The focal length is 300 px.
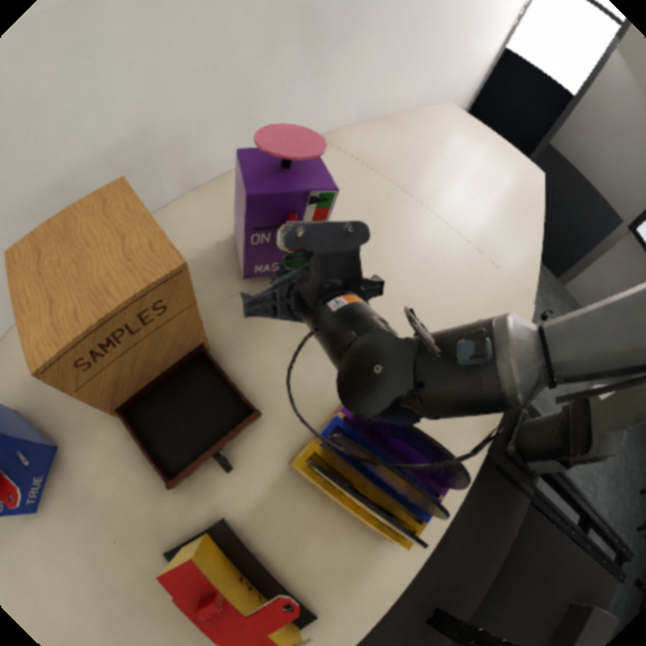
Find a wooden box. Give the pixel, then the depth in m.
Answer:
(102,268), 0.188 m

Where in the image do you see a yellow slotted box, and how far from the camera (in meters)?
[209, 594], 0.156 meters

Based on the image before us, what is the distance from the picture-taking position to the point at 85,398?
21.2 cm

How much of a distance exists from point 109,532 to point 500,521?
1.834ft

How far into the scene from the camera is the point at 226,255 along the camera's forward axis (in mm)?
442

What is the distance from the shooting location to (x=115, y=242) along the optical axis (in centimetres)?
20.1

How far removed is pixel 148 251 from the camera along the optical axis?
0.20m

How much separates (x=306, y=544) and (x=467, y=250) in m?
0.63

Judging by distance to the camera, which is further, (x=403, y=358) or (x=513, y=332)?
(x=403, y=358)

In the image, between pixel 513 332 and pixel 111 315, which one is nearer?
pixel 513 332

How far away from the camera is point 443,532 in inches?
12.62

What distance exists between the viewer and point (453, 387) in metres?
0.15

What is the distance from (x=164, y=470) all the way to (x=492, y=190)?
110.0cm

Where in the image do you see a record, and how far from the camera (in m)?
(364,451), 0.229 m

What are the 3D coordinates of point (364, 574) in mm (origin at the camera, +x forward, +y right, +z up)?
(278, 52, -318)

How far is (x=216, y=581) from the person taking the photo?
174 mm

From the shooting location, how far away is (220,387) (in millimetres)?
341

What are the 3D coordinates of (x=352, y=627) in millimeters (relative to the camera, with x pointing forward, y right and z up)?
(236, 38, -392)

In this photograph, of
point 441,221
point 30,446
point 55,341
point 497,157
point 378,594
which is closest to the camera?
point 55,341

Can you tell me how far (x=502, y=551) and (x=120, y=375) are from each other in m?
0.59
